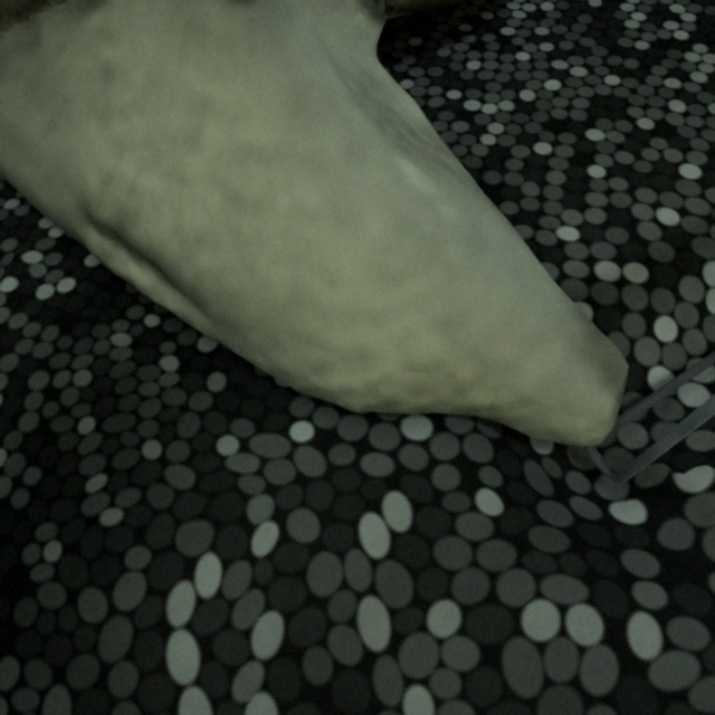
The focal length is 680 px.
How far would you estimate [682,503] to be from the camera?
0.278 meters

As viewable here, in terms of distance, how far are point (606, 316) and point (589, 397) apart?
84mm

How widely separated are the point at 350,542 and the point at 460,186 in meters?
0.163

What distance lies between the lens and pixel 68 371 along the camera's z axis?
32.9cm

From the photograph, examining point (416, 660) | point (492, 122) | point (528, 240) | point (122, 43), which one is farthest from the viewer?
point (492, 122)

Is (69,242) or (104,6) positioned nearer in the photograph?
(104,6)

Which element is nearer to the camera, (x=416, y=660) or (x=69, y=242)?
(x=416, y=660)

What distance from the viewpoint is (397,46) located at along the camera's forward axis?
45.5 cm

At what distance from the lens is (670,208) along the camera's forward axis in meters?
0.365

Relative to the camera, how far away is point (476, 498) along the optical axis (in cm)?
27.9

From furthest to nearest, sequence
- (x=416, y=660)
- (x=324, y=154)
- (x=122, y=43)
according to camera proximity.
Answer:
(x=122, y=43), (x=324, y=154), (x=416, y=660)

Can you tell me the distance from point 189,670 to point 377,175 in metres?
0.201

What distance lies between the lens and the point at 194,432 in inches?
12.05

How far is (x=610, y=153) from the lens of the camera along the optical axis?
1.276ft

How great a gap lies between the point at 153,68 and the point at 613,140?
25.8 cm

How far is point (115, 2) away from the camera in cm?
30.0

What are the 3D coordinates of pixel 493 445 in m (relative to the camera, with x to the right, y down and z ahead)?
(0.059, 0.038, 0.298)

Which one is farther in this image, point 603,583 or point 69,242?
point 69,242

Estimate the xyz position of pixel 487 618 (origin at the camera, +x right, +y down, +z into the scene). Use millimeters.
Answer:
(48, 96, 251)

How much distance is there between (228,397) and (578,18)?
0.356 meters

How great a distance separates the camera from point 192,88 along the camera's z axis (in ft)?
0.930

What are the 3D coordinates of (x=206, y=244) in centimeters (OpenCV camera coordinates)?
(-6.2, -4.7, 28.0)

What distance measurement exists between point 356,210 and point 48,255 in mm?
201
